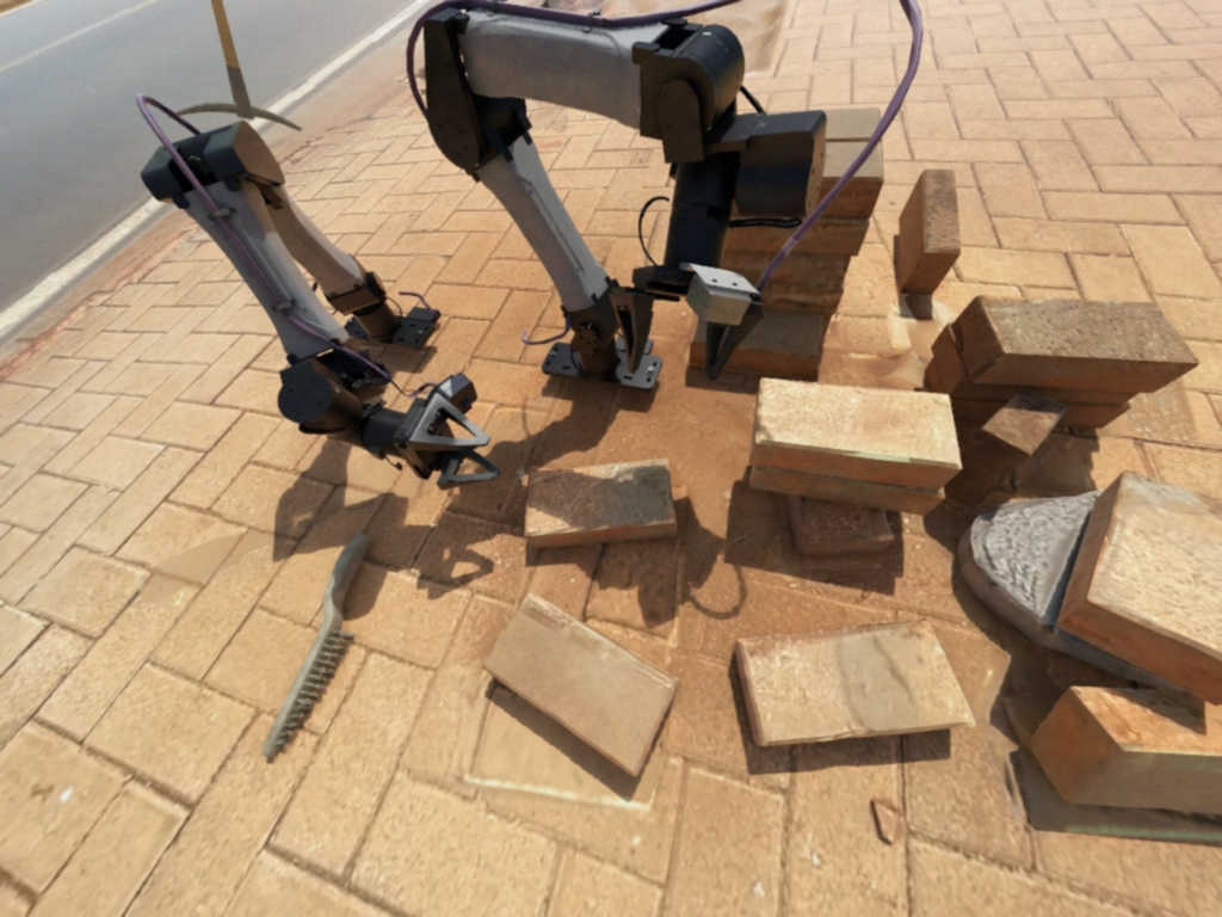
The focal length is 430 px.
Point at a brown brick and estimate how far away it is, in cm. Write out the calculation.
Pixel: (1022, 330)
Edge pixels: (1073, 387), (1077, 299)
Size in pixels = sqrt((1077 - 1073)**2 + (387 - 299)**2) = 88 px
Physical size ~ 10.6 cm
Distance = focal length * physical size / size in pixels = 430 * 10.6 / 88 = 51.8 cm
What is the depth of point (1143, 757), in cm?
33.5
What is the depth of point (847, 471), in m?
0.475
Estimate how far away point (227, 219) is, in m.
0.448
